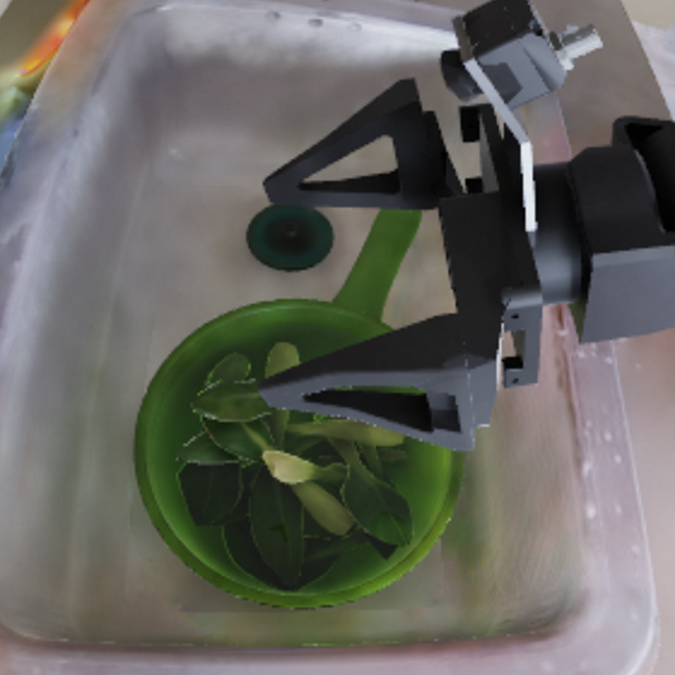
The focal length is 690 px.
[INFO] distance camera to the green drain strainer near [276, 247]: 54 cm.
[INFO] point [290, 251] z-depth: 54 cm.
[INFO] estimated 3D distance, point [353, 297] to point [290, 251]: 13 cm.
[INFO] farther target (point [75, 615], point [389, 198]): Point [75, 615].
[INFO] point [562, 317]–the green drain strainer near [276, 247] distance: 26 cm.
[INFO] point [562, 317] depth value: 36 cm.
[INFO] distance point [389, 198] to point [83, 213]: 20 cm.
